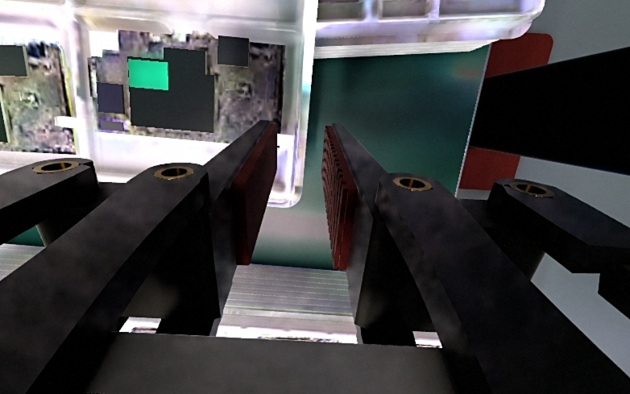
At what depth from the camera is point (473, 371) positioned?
1.9 cm

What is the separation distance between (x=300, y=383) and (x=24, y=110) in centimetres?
19.7

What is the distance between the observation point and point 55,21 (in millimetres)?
129

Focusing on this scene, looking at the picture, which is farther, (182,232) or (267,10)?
(267,10)

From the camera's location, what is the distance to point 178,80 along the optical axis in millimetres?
136

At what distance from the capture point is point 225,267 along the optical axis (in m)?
0.056

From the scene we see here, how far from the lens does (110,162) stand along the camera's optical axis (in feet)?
0.476

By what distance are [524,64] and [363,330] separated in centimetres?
111.2

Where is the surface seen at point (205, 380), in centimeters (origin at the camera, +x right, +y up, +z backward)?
(-0.8, -1.4, -2.0)

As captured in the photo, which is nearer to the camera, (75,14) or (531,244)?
(531,244)

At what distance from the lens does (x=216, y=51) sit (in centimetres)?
13.6

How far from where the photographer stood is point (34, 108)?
0.448ft

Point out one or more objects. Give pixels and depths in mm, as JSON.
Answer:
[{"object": "circuit board", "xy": [205, 86], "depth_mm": 138}]

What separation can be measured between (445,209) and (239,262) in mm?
46

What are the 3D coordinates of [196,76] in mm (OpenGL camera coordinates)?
(-59, 58, -136)

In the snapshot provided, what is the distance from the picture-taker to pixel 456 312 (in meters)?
0.022

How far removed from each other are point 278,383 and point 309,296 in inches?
7.59

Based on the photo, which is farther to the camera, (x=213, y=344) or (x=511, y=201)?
(x=511, y=201)
